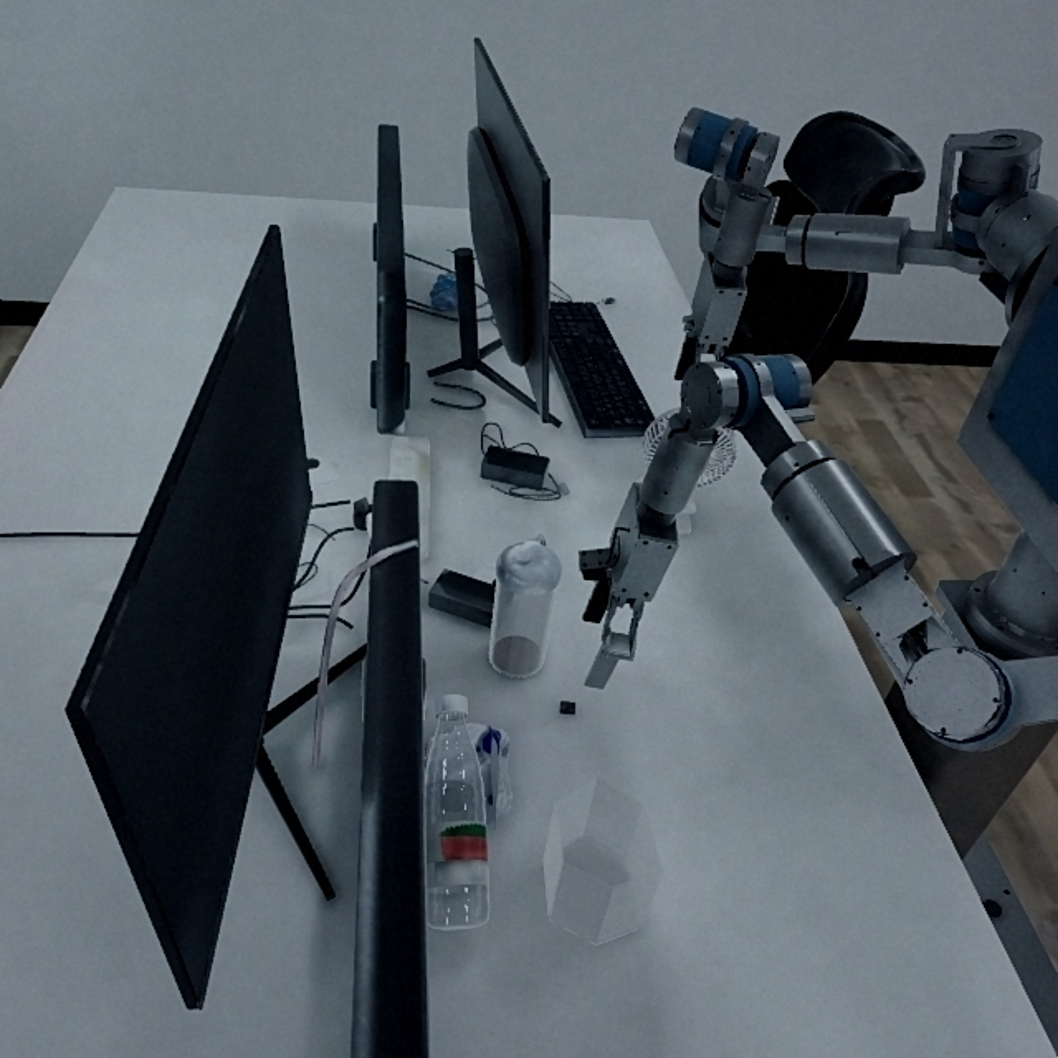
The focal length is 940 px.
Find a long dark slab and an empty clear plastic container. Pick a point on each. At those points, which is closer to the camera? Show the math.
Long dark slab: pixel (386, 1025), depth ≈ 58.6 cm
Empty clear plastic container: pixel (600, 893), depth ≈ 85.3 cm
Compare the depths: 58.6 < 85.3
Closer to the camera: long dark slab
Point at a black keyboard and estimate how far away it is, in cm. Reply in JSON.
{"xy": [600, 399], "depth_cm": 163.0}
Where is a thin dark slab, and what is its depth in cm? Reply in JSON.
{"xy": [389, 207], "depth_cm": 159.1}
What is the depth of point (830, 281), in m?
1.70
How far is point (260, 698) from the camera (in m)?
0.92
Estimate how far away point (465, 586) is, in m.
1.23
